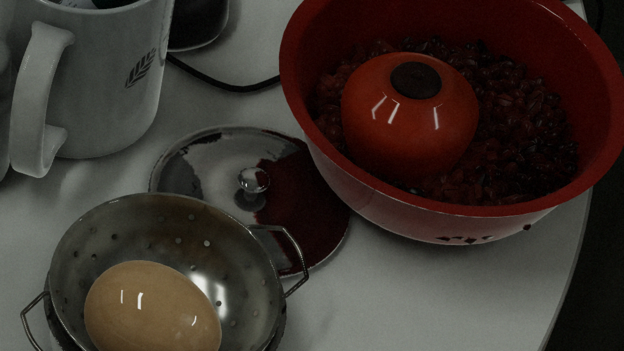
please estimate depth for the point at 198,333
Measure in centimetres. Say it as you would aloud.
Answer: ninety centimetres
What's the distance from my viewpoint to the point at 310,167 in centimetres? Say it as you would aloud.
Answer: one hundred three centimetres
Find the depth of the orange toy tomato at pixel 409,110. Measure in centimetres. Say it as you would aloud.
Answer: ninety-nine centimetres
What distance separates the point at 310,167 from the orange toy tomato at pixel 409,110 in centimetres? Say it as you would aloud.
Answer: six centimetres
